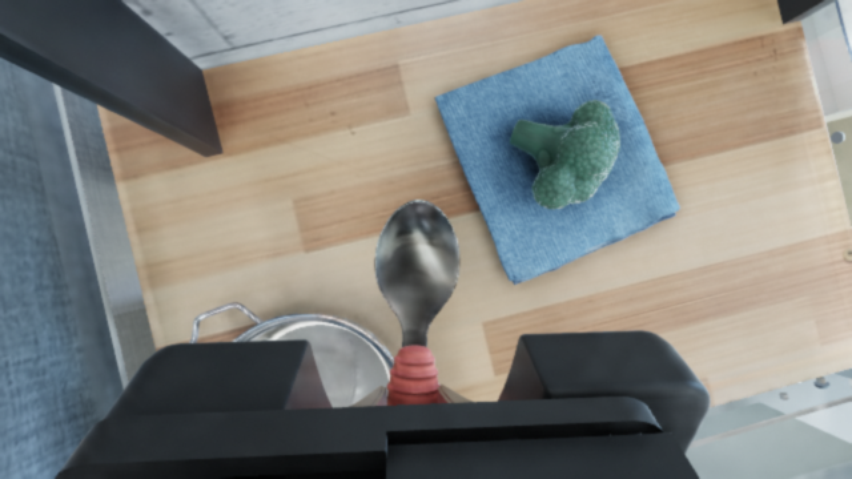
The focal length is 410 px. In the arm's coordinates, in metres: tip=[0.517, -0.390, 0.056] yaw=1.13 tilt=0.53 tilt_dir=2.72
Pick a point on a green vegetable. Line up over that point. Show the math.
Green vegetable: pixel (561, 153)
Going straight down, the gripper lands at: (409, 350)
Gap right in the image ≈ 0.074 m
Gap up in the image ≈ 0.100 m
Image right, in the arm's axes = (cos(yaw), sin(yaw)) = (cos(1.13), sin(1.13)) = (0.427, 0.904)
Image up, in the arm's axes = (-sin(yaw), cos(yaw)) = (-0.904, 0.427)
Move = gap right · image right + gap up · image up = 0.074 · (0.427, 0.904) + 0.100 · (-0.904, 0.427) = (-0.059, 0.110) m
Target = tip + move = (0.517, -0.390) + (-0.059, 0.110) = (0.458, -0.280) m
Distance to move = √((-0.059)² + 0.110²) = 0.125 m
Lined up before the move (within 0.02 m)? 0.125 ≥ 0.02, so no
